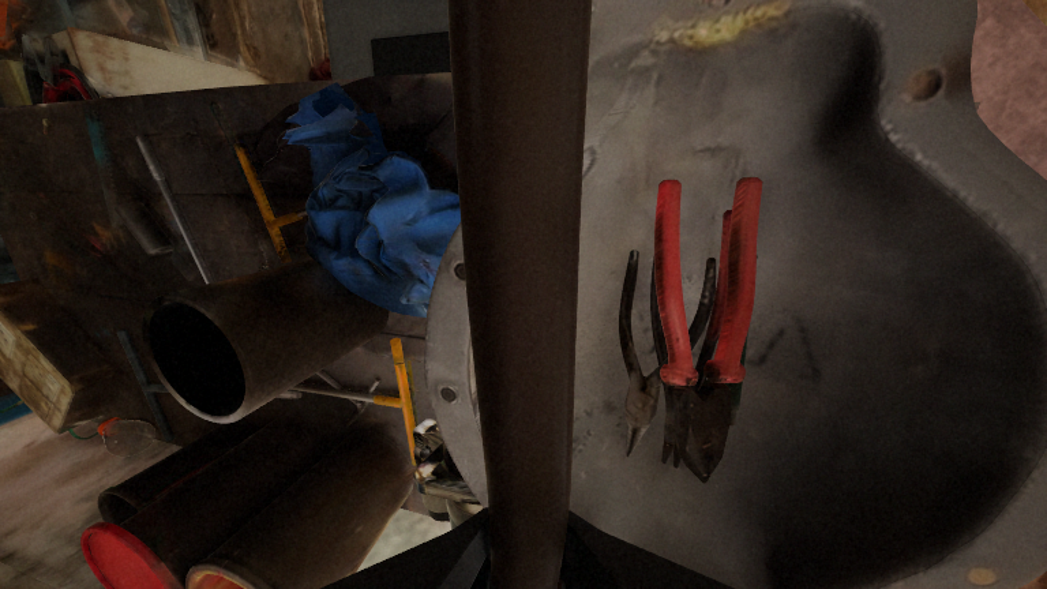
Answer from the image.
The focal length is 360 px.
true width of the hollow metal cylinder = 8.8 centimetres
which nearer the red handled pliers at (704, 446) or the blue cloth rag at (391, 267) = The red handled pliers
the hollow metal cylinder camera depth = 26.2 centimetres
estimated depth of the pliers at (640, 400) = 23.5 centimetres
